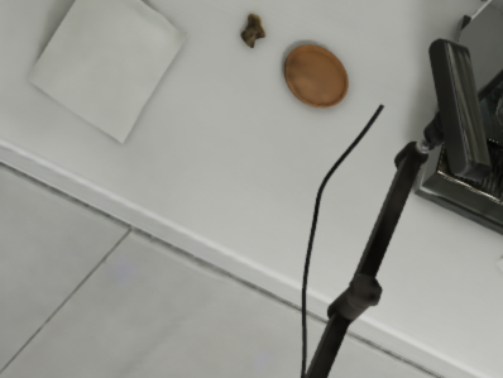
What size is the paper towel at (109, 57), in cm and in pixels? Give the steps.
Actual span ≈ 15.0 cm
Opposite edges: (60, 25), (155, 86)
Apparent span = √((155 − 60)² + (86 − 25)²) = 113 px
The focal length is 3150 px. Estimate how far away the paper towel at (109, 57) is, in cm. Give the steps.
Distance from the camera = focal length × actual span / apparent span = 3150 × 15.0 / 113 = 418.1 cm
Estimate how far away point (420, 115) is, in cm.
439.7
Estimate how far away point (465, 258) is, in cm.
432.8
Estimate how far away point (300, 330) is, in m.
4.270
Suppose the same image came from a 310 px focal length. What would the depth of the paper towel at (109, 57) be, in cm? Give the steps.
Distance from the camera = focal length × actual span / apparent span = 310 × 15.0 / 113 = 41.2 cm
